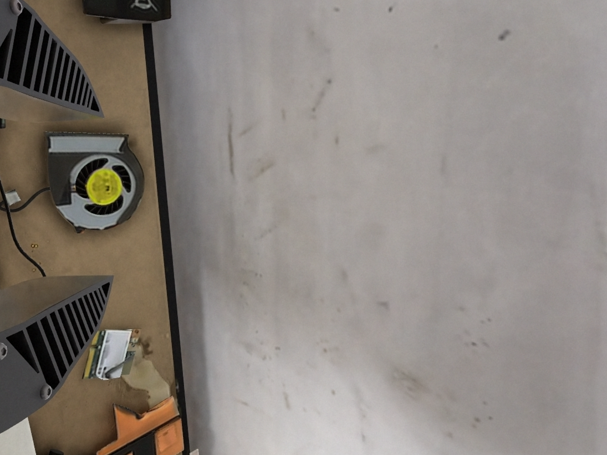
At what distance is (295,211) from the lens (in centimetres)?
26.9

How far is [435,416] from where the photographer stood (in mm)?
227

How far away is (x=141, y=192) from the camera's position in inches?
11.48

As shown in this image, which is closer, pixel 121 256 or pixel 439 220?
pixel 439 220

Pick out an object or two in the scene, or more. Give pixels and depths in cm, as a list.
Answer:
- grey cooling fan (87,184): 27.1 cm
- white green wifi card (111,342): 29.8 cm

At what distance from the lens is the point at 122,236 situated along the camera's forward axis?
296 mm

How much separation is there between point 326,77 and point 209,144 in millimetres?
97

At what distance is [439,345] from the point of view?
0.220m

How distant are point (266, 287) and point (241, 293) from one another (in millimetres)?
24

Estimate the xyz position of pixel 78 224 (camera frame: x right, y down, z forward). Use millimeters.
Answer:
(-110, -2, 272)

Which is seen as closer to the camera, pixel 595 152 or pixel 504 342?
pixel 595 152

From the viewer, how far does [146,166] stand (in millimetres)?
300

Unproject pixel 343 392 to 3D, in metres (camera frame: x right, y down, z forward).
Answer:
(0.019, 0.077, 0.265)

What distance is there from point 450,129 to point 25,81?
0.137m

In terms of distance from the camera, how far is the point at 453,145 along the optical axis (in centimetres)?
20.2

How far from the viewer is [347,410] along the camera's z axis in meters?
0.265

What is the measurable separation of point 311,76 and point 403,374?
0.439 ft

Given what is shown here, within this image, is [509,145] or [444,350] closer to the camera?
[509,145]
